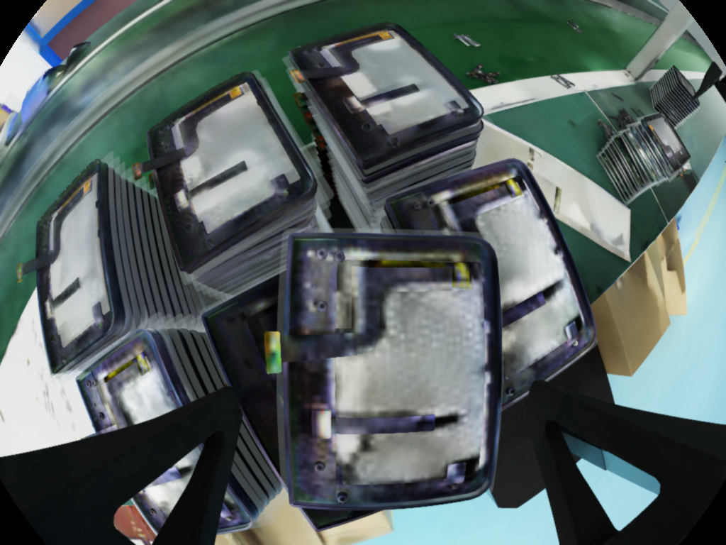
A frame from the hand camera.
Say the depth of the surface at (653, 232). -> Looks like 322 mm.
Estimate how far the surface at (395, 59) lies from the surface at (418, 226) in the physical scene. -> I'd say 128 mm.
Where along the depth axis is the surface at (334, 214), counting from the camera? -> 328 mm, roughly.
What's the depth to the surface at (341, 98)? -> Approximately 156 mm.
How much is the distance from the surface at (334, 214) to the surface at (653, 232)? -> Looks like 552 mm.
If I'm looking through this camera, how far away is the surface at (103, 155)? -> Maybe 369 mm.
